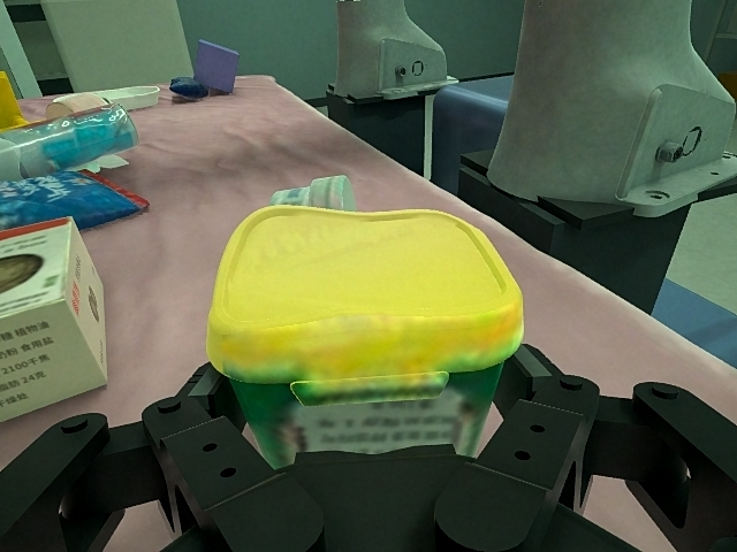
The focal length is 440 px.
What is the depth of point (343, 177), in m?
0.27
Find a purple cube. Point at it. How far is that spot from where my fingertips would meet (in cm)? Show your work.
Where the fingertips would meet: pixel (369, 360), depth ≈ 15.3 cm
Purple cube: pixel (221, 62), depth ≈ 81.7 cm
Forward = object depth - fingertip depth = 81.7 - 15.3 = 66.4 cm
Right of the fingertips ≈ -27.0 cm
Down from the fingertips ≈ -42.2 cm
Total distance = sqrt(forward^2 + right^2 + down^2) = sqrt(66.4^2 + (-27.0)^2 + (-42.2)^2) = 83.2 cm
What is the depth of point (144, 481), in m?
0.10
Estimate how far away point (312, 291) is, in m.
0.12
